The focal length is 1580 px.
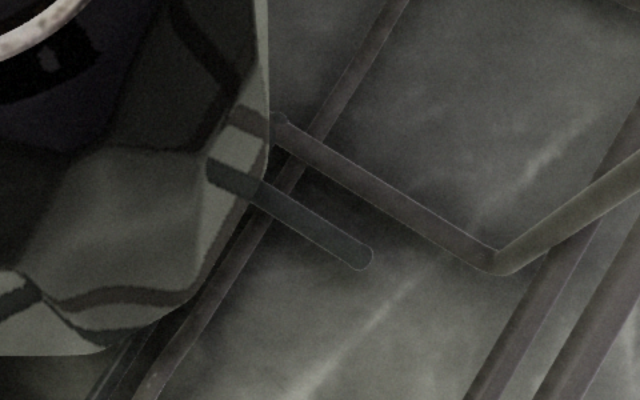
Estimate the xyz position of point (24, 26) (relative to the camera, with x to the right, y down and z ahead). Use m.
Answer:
(-0.030, -0.018, 0.159)

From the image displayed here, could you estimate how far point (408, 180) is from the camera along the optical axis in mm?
290

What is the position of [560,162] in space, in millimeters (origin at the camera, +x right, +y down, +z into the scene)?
(44, -7, 294)

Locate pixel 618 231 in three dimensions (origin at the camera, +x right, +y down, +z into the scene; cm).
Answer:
(5.4, 0.6, 29.2)

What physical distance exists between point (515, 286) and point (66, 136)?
5.48 inches

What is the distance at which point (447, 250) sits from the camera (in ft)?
0.920

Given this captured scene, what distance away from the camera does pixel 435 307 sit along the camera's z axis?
11.21 inches

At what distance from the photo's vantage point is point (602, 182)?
22.0 centimetres

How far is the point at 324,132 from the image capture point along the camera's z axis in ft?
0.936

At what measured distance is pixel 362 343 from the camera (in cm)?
28.1

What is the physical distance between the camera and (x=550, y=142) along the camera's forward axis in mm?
295

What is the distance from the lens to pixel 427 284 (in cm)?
28.5

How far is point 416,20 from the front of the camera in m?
0.298
